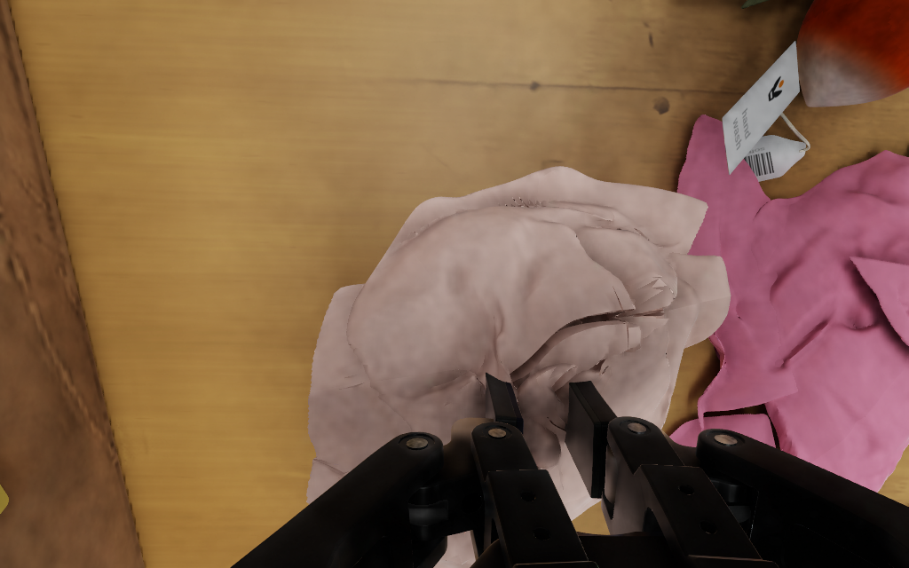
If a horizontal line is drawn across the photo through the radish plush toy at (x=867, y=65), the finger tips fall below it.
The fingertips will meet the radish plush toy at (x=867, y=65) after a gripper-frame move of 6.5 inches right, 4.6 inches up and 3.7 inches forward.
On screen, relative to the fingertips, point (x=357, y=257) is higher.
